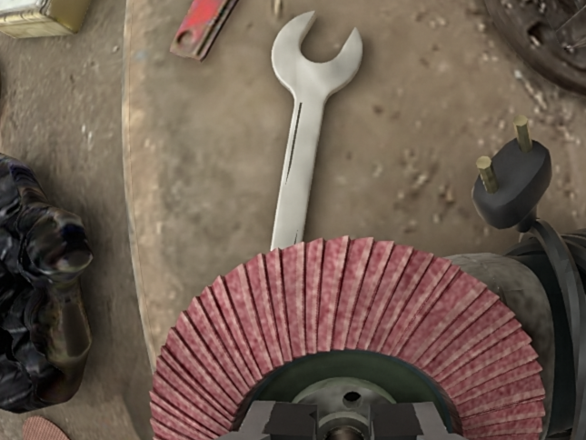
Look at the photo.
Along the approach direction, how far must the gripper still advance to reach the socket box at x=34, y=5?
3.3in

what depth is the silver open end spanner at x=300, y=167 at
6.2in

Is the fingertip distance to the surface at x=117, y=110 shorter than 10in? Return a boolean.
true

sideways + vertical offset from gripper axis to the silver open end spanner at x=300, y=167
left 0.7in / up 2.7in

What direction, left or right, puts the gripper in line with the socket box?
left

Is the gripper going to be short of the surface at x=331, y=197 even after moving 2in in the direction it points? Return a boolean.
true

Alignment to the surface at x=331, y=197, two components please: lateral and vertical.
left 0.2in / up 2.3in

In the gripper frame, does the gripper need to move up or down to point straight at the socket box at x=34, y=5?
up

